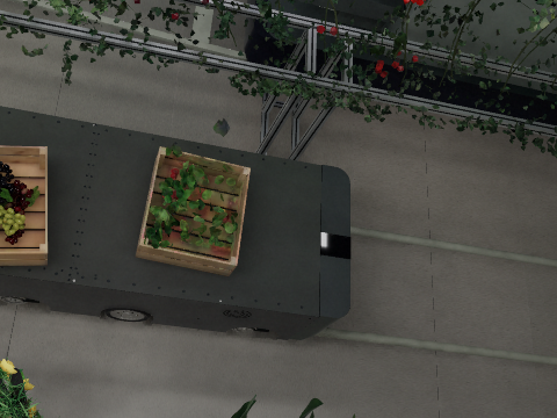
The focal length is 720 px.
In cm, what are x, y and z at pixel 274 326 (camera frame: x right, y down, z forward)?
(-1.8, 51.3, 312.0)

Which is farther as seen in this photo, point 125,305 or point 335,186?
point 335,186

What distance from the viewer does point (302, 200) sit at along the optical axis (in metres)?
3.145

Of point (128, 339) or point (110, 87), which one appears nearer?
point (128, 339)

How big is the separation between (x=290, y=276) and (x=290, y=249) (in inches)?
4.88

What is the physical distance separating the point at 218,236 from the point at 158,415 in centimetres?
82.7

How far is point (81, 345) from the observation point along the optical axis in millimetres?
3078

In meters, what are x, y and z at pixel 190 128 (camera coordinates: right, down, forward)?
(-0.450, -0.414, 3.664)

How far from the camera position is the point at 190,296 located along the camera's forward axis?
281.9 cm

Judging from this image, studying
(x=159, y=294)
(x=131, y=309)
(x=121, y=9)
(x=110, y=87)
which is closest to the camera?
(x=121, y=9)

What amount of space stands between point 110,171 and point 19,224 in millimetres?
440

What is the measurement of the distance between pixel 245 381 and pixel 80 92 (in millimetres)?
1632

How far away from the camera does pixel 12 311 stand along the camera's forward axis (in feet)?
9.986

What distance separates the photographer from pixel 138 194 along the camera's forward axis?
2.921 m

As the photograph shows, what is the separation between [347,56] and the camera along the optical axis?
2.768m

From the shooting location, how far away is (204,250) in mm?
2905

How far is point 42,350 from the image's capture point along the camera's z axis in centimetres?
302.1

